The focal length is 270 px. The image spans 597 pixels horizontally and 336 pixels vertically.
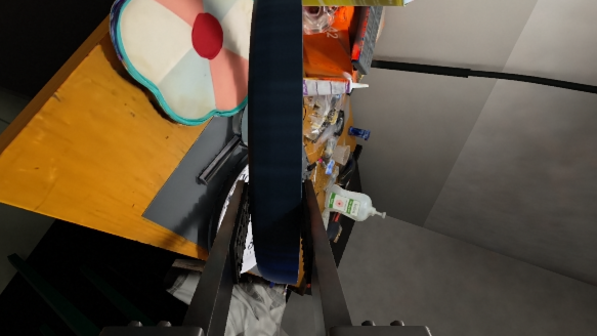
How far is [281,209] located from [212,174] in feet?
0.88

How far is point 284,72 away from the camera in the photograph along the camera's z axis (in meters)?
0.13

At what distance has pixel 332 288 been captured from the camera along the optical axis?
9.3 cm

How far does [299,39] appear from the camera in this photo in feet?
0.44

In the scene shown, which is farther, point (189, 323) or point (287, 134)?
point (287, 134)

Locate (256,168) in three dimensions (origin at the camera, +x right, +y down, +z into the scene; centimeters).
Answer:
(-2.2, 0.0, 13.6)

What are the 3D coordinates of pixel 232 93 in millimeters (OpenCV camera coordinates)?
(-94, -104, 375)

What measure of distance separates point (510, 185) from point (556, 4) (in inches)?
27.70

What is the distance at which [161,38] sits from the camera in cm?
26.6

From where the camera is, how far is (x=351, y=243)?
1.89 metres

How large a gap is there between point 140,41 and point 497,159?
1.04m

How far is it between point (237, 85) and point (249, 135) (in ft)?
0.88

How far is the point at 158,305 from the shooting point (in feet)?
3.64

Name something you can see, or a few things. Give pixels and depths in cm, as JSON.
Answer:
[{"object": "white glue tube", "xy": [316, 86], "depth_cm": 54.3}, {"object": "white lotion bottle", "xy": [360, 209], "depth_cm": 94.0}, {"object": "desk lamp", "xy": [583, 87], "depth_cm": 50.1}, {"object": "plastic bag", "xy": [312, 122], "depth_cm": 64.2}]

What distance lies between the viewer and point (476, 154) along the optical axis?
943 millimetres

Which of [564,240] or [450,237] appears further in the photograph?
[450,237]

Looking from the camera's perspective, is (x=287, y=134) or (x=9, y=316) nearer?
(x=287, y=134)

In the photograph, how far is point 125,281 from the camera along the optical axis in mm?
1198
